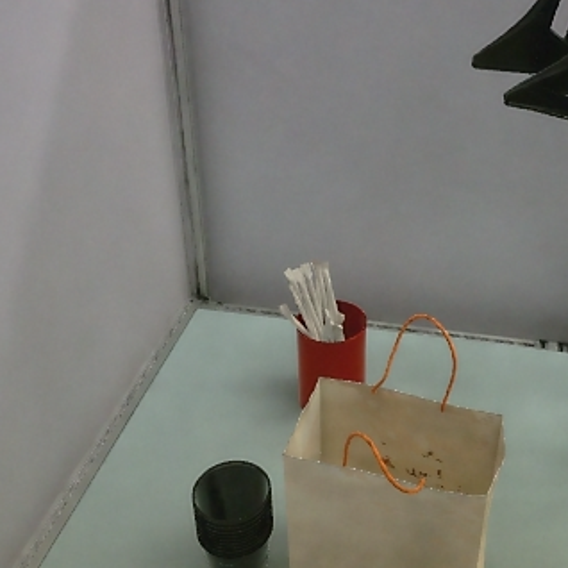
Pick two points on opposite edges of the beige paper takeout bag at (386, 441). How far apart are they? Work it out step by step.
Physical span ≈ 23.5 cm
Edge pixels: (289, 441), (505, 441)
Apparent span = 505 - 289 = 216 px
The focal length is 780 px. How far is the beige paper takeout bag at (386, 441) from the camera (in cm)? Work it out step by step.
Distance from the camera = focal length * physical span / apparent span = 780 * 23.5 / 216 = 84.9 cm
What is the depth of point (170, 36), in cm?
126.2
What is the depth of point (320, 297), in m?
1.201
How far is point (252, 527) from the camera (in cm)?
87.2
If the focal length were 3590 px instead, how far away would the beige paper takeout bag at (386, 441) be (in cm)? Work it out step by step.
Distance from the camera = focal length * physical span / apparent span = 3590 * 23.5 / 216 = 390.6 cm
